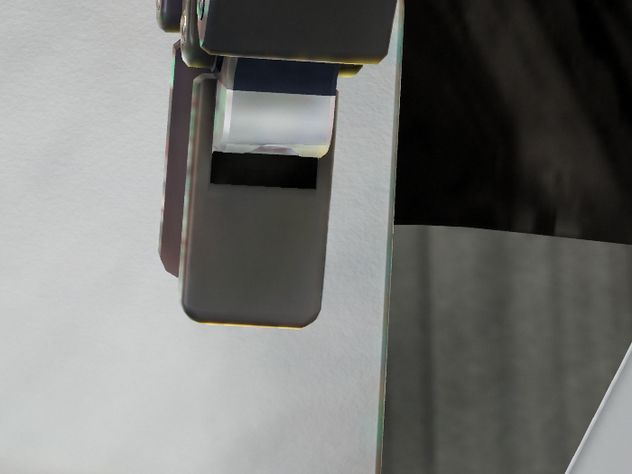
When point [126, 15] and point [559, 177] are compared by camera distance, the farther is point [559, 177].
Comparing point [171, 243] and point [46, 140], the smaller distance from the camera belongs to point [171, 243].
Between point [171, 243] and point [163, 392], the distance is 17.9 cm.
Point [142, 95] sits 81.3 cm from the camera.
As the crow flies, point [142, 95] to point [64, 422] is 8.9 cm.
